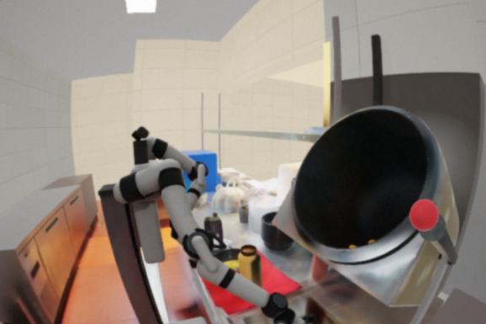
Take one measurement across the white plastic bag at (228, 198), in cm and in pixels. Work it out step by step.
True size ≈ 25.4 cm
Endpoints: (223, 214), (234, 181)
Size in the image = √((234 − 223)² + (214 − 181)²) = 35 px
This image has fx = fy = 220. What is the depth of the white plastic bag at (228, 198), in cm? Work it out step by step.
Depth = focal length × true size ÷ size in the image = 220 × 25.4 ÷ 35 = 159.7 cm
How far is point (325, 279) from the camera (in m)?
0.896
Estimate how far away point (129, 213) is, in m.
0.772
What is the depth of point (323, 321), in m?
0.735
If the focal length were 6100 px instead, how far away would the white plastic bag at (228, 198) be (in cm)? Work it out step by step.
Depth = focal length × true size ÷ size in the image = 6100 × 25.4 ÷ 35 = 4426.9 cm
